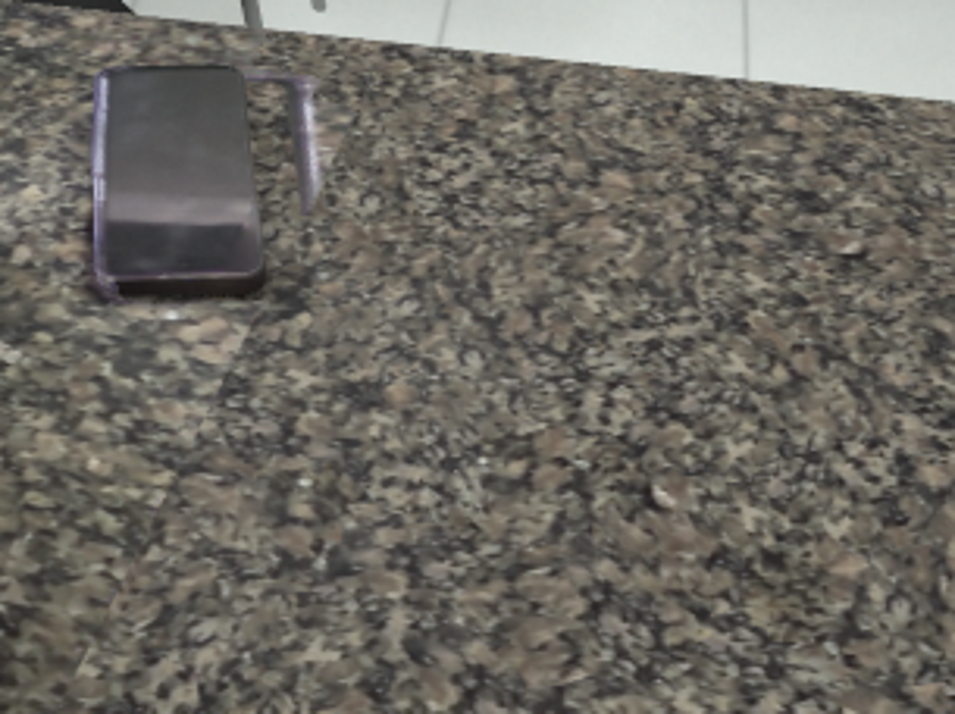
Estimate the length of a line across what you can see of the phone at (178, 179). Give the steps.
Physical span ≈ 7.6 cm
Edge pixels: (94, 182), (253, 177)
Span in pixels = sqrt((253 - 94)^2 + (182 - 177)^2) = 159 px
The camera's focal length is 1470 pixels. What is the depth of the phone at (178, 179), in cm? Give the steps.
Distance from the camera = focal length * physical span / span in pixels = 1470 * 7.6 / 159 = 70.3 cm
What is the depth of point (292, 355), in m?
0.669
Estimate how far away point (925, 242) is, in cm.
75.5
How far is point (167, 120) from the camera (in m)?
0.751
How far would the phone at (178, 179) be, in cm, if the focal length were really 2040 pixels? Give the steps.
Distance from the camera = focal length * physical span / span in pixels = 2040 * 7.6 / 159 = 97.5 cm
